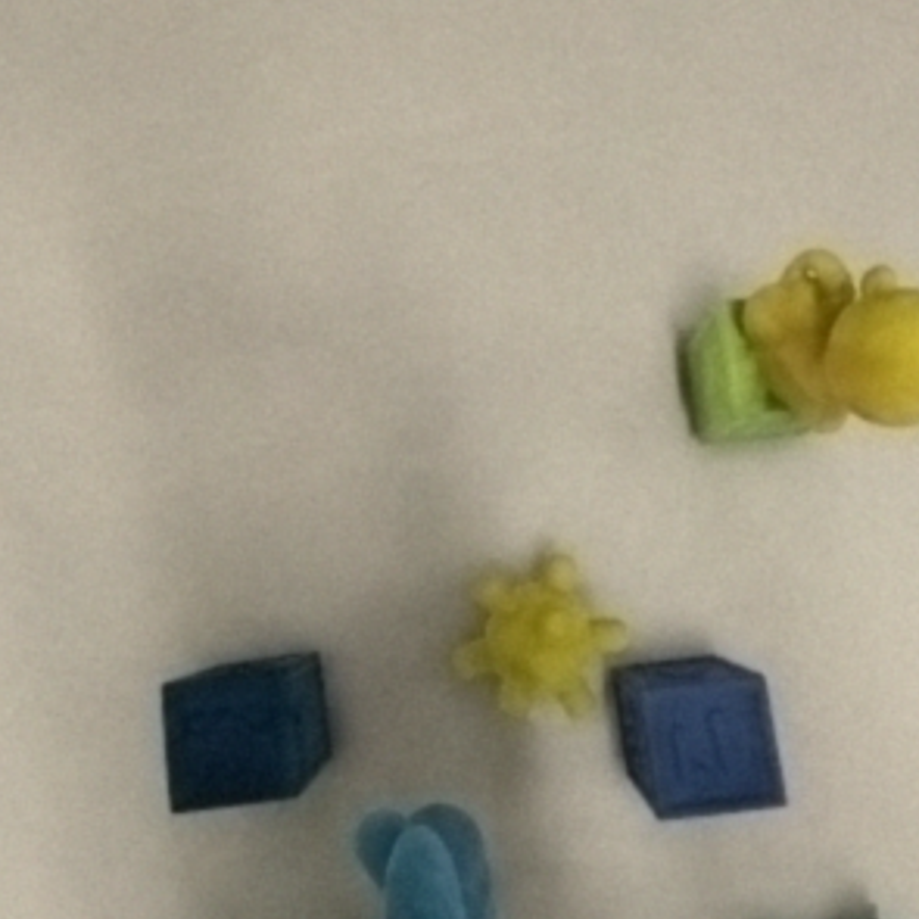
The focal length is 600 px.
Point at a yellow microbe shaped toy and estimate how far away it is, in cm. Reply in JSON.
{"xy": [549, 655], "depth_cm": 25.3}
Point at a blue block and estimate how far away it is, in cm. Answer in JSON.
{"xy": [693, 718], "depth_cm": 25.2}
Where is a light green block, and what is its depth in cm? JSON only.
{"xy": [758, 409], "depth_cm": 26.2}
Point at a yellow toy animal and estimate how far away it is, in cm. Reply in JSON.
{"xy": [839, 344], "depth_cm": 20.8}
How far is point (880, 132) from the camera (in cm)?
33.2
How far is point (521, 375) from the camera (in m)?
0.323
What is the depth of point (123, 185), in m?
0.339
